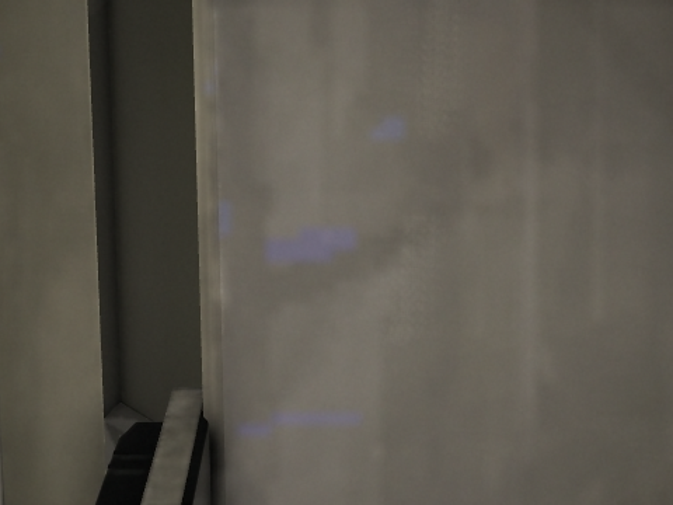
<question>Camera-to-pixel (x=405, y=38) range?</question>
<answer>Around 14.4 cm.</answer>
<question>What depth does the camera see pixel (x=645, y=212) at?</question>
<answer>Around 17.3 cm.</answer>
<question>How far back from pixel (x=170, y=14) is pixel (x=119, y=413) along the optical axis?</question>
<answer>Around 8.9 cm.</answer>
<question>How far back from the lens is pixel (x=222, y=206)?</question>
<answer>Around 13.0 cm.</answer>
